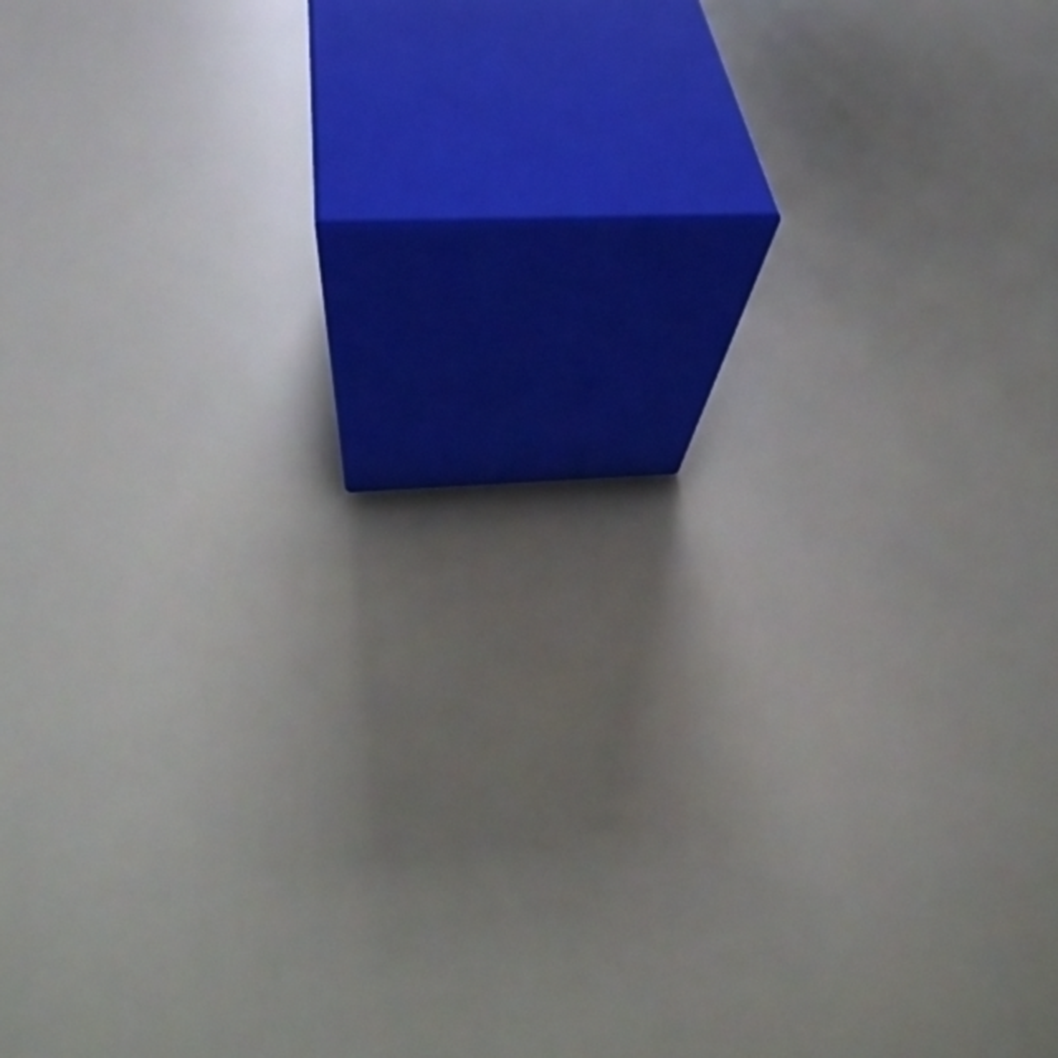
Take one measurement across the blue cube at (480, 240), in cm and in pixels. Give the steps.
Physical span ≈ 5.9 cm
Edge pixels: (317, 247), (776, 230)
Span in the image = √((776 − 317)² + (247 − 230)²) = 459 px
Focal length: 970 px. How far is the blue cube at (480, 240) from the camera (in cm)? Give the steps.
Depth = focal length × physical span ÷ span in the image = 970 × 5.9 ÷ 459 = 12.5 cm
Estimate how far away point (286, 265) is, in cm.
19.5
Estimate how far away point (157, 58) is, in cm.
22.4
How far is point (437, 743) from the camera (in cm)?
14.8
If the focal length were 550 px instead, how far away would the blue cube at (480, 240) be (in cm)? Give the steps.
Depth = focal length × physical span ÷ span in the image = 550 × 5.9 ÷ 459 = 7.1 cm
